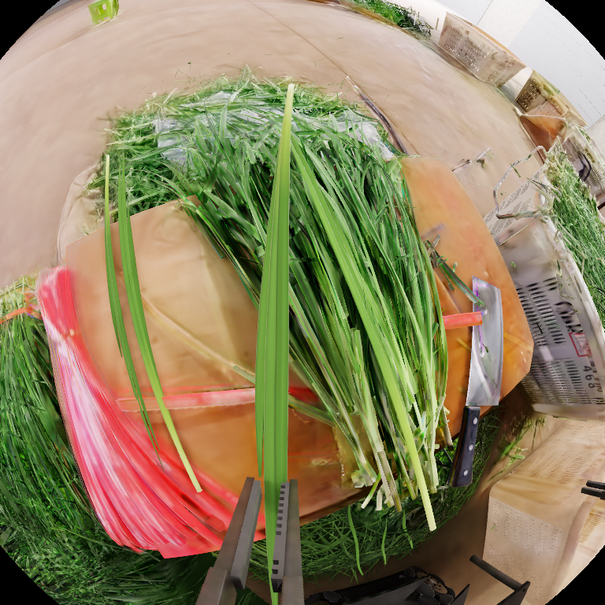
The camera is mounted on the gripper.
Behind the red plastic ties located at 113,460, at a greater camera distance, sits the cleaver located at 461,470, by five centimetres.
Judging by eye, the long green leaf located at 276,410 is eleven centimetres from the camera.
The depth of point 536,268 is thirty-seven centimetres.
